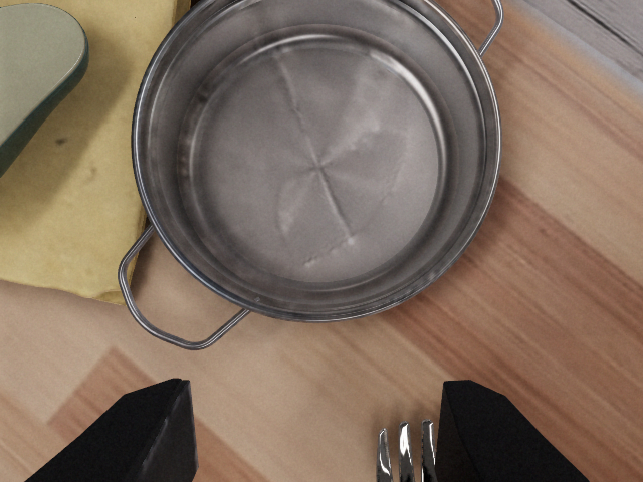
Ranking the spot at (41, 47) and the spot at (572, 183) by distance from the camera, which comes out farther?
the spot at (572, 183)
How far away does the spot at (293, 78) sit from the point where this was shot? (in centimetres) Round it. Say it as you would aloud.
sixteen centimetres
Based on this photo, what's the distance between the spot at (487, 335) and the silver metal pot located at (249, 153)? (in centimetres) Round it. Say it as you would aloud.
ten centimetres
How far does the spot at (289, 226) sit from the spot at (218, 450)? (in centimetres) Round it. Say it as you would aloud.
seven centimetres
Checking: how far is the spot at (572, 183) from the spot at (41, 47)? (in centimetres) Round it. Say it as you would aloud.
seventeen centimetres
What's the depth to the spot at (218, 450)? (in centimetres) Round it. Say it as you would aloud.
fifteen centimetres
